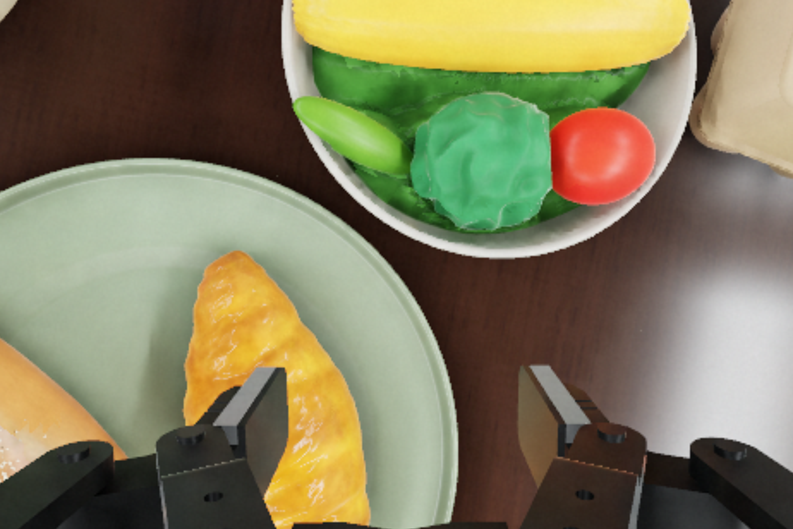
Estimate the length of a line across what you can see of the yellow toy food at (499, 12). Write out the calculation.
True size ≈ 15.2 cm
Edge pixels: (295, 12), (689, 12)
Size in the image = 689 − 295 = 394 px
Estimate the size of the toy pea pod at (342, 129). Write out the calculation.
True size ≈ 5.0 cm
Edge pixels: (293, 105), (410, 163)
Size in the image = √((410 − 293)² + (163 − 105)²) = 131 px
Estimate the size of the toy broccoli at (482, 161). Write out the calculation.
True size ≈ 5.3 cm
Edge pixels: (411, 161), (550, 161)
Size in the image = 550 − 411 = 139 px
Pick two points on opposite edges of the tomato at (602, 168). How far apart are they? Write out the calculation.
True size ≈ 3.7 cm
Edge pixels: (602, 108), (602, 203)
Size in the image = 203 − 108 = 95 px
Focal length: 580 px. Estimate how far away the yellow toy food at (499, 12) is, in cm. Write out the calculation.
Distance from the camera = focal length × true size / size in the image = 580 × 15.2 / 394 = 22.4 cm
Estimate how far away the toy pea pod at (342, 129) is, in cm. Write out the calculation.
Distance from the camera = focal length × true size / size in the image = 580 × 5.0 / 131 = 22.1 cm
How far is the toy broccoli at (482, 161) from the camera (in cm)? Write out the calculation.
Distance from the camera = focal length × true size / size in the image = 580 × 5.3 / 139 = 22.1 cm
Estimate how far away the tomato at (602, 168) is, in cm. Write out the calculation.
Distance from the camera = focal length × true size / size in the image = 580 × 3.7 / 95 = 22.6 cm
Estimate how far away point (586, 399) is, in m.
0.135
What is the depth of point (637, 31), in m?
0.223
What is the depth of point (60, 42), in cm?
26.3
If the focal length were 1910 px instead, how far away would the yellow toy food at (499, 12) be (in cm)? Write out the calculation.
Distance from the camera = focal length × true size / size in the image = 1910 × 15.2 / 394 = 73.7 cm
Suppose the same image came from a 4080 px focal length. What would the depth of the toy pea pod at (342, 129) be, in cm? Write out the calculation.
Distance from the camera = focal length × true size / size in the image = 4080 × 5.0 / 131 = 155.7 cm
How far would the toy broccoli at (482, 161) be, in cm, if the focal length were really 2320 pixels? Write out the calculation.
Distance from the camera = focal length × true size / size in the image = 2320 × 5.3 / 139 = 88.5 cm
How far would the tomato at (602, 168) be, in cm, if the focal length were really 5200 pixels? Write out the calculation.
Distance from the camera = focal length × true size / size in the image = 5200 × 3.7 / 95 = 202.5 cm
